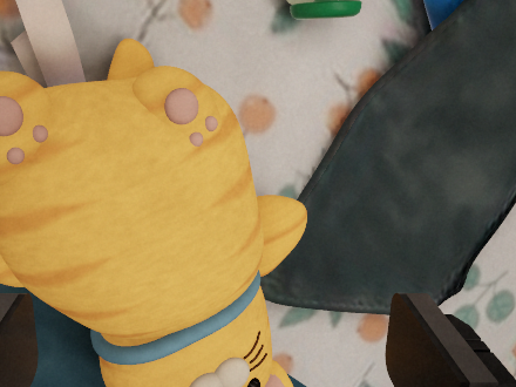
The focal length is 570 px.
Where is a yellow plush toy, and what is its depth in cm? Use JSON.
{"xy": [76, 214], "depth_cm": 21.5}
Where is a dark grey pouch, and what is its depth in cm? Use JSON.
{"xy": [469, 99], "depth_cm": 34.0}
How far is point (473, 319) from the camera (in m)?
0.451
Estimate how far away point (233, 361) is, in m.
0.269
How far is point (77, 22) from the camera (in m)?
0.284
